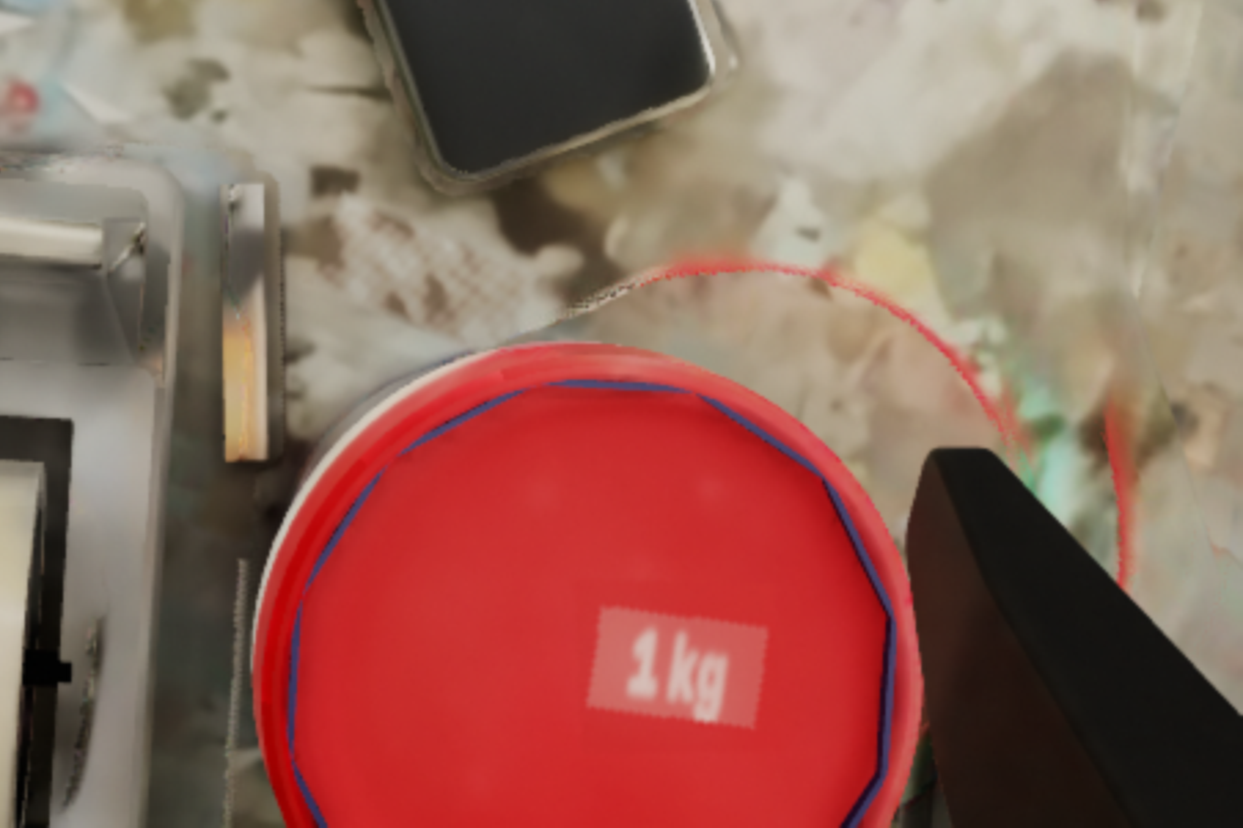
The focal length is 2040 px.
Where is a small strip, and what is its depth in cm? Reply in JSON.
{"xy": [246, 383], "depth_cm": 49.6}
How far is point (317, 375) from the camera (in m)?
0.504
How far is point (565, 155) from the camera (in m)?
0.509
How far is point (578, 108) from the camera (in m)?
0.502
